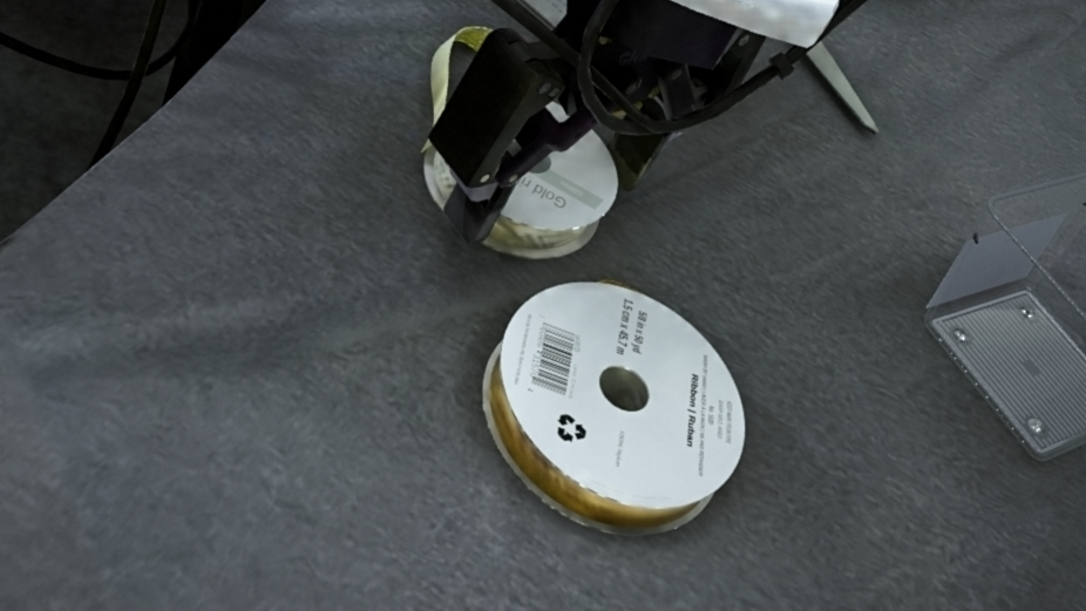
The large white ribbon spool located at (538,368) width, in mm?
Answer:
97
